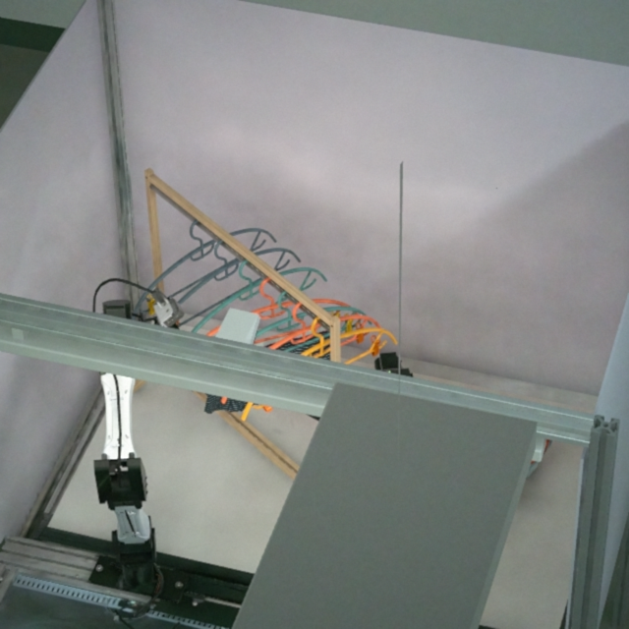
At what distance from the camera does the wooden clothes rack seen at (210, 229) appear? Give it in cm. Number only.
461
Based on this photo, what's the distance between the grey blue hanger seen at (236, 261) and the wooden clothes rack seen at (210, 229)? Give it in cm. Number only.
10
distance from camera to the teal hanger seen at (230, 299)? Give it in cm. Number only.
458
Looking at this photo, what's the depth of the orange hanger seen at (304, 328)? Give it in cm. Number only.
450
